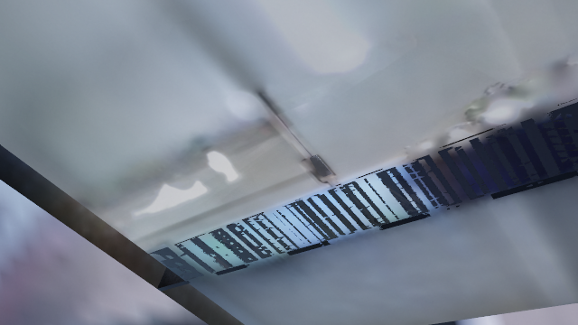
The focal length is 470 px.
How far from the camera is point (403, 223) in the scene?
2.087 metres

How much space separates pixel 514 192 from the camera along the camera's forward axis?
183.2cm

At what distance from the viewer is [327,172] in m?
1.953

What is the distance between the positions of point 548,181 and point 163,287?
2.240 meters

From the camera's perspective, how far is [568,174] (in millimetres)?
1719

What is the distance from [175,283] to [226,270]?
0.434m

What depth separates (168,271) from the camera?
305.1 centimetres

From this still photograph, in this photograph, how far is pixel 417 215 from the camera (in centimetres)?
203.1

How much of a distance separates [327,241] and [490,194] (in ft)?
2.583

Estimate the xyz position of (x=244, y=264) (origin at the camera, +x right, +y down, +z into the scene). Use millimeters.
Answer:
(-245, 562, 2588)

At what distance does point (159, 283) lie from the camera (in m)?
3.015

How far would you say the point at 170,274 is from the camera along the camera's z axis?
3006mm

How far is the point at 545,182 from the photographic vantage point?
1766 millimetres

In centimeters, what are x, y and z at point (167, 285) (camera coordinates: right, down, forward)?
(-75.6, 76.7, 293.7)

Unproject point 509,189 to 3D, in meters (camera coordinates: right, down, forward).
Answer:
(0.852, 0.103, 1.823)
